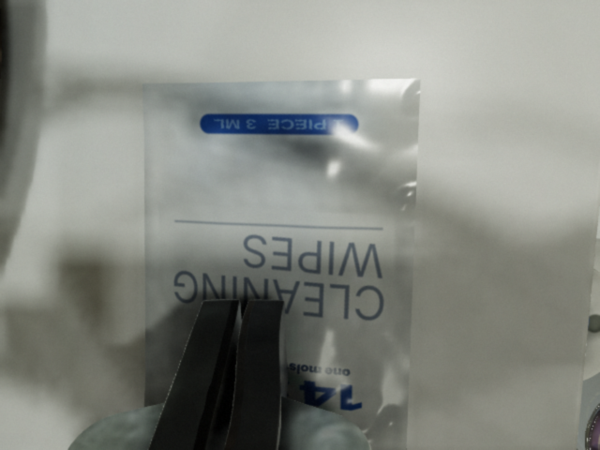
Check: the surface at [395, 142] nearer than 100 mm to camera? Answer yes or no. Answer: Yes
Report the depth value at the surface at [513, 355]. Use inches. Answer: 3.4 in
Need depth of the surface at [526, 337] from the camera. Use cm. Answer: 8.6 cm
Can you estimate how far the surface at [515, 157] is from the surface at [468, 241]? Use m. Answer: 0.017 m
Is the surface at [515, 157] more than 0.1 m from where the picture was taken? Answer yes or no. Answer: No
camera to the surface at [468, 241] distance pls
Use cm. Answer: 8.6 cm
